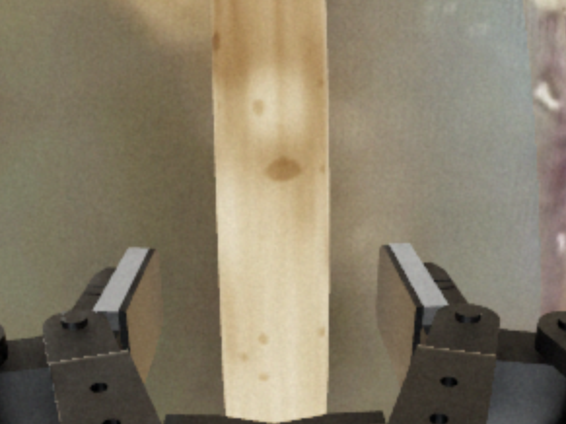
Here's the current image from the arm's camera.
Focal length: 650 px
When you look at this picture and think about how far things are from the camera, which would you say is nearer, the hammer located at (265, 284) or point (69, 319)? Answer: Point (69, 319)
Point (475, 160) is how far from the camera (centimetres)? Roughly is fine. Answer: 17 cm
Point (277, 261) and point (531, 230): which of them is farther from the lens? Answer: Point (531, 230)
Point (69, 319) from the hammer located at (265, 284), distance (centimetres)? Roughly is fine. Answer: 5 cm
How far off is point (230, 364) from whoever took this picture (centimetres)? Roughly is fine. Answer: 16 cm
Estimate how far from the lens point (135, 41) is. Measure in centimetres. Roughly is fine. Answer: 16 cm
